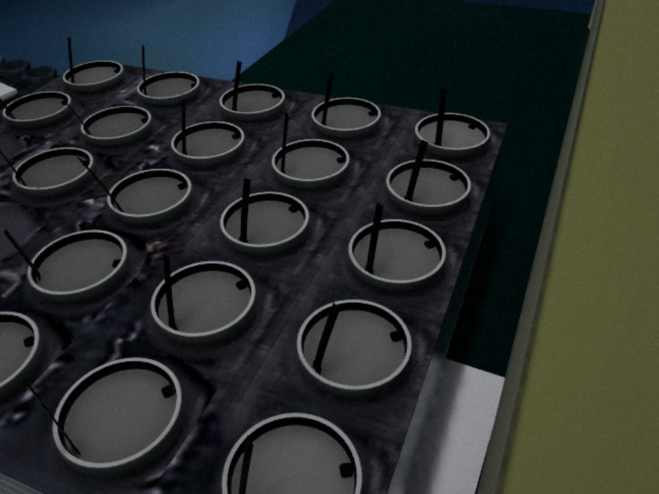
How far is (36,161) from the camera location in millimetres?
349

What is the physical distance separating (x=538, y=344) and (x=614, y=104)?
130 mm

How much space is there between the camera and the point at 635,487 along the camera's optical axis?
10.3cm

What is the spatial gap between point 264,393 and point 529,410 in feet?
0.412

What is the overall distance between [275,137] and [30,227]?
15.9 centimetres

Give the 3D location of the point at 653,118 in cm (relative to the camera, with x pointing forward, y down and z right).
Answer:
(20.5, -4.7, 11.8)

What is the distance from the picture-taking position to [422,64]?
63.8 cm

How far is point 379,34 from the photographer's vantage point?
2.336ft

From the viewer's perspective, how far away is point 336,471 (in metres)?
0.192

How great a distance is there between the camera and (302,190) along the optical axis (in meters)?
0.327

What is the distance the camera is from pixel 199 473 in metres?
0.194

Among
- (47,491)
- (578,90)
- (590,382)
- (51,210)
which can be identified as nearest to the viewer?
(590,382)

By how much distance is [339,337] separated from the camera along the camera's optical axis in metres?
0.237

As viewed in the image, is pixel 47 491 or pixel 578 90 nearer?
pixel 47 491

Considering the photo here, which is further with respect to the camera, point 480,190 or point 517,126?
point 517,126

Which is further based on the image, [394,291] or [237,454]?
[394,291]

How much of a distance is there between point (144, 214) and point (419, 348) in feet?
0.537

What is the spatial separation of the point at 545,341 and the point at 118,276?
206 mm

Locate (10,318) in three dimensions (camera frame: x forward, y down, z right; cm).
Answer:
(24.6, 3.2, -14.4)

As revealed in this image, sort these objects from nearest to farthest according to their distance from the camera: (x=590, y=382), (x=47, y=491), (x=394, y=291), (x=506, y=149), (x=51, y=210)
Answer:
1. (x=590, y=382)
2. (x=47, y=491)
3. (x=394, y=291)
4. (x=51, y=210)
5. (x=506, y=149)

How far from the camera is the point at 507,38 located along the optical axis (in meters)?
0.688

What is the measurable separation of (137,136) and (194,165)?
0.186 feet

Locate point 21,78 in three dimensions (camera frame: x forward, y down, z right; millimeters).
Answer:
(838, -259, -474)
